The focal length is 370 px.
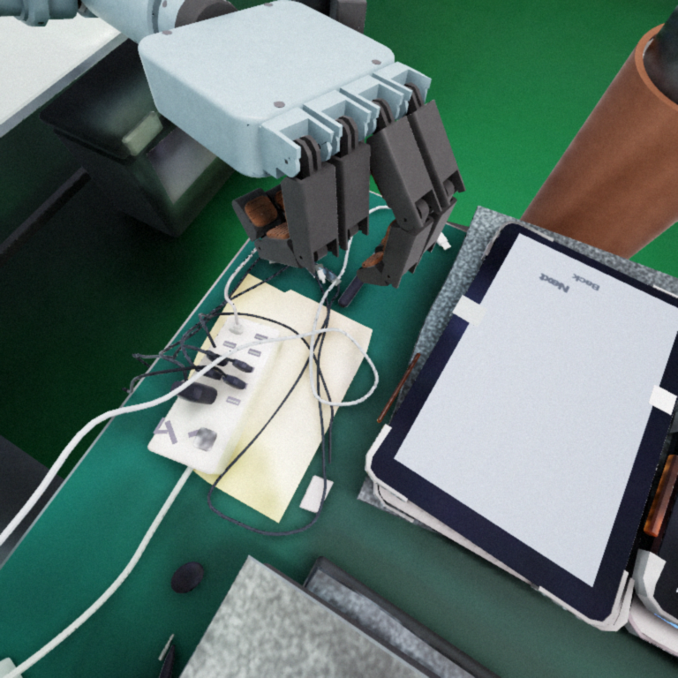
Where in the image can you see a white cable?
(93, 424)

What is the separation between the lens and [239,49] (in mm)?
182

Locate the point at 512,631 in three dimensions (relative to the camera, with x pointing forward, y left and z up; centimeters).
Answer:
(26.7, -12.6, -21.3)

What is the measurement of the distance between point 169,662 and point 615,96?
0.62 meters

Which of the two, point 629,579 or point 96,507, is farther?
point 96,507

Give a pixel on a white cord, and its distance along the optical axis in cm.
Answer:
[31, 660], 24.4 cm

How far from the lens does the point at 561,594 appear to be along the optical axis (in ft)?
0.71

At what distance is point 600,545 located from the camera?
0.742 ft

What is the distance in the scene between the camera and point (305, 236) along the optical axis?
0.18 meters

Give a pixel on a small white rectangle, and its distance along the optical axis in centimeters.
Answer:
[314,494], 29.7 centimeters

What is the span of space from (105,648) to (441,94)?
189.5 cm

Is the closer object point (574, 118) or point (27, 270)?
point (27, 270)

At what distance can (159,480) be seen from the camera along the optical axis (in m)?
0.31

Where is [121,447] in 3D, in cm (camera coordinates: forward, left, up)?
(31.7, 18.8, -9.3)

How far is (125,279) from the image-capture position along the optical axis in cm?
124.2

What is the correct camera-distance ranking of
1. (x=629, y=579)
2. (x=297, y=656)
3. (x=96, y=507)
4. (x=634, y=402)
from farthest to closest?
1. (x=96, y=507)
2. (x=634, y=402)
3. (x=629, y=579)
4. (x=297, y=656)

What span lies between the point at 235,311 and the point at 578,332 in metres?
0.27

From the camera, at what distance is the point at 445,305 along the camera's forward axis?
308 mm

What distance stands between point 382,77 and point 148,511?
34.3cm

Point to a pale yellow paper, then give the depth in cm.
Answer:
[282, 460], 30.9 cm

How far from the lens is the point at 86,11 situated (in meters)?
0.27
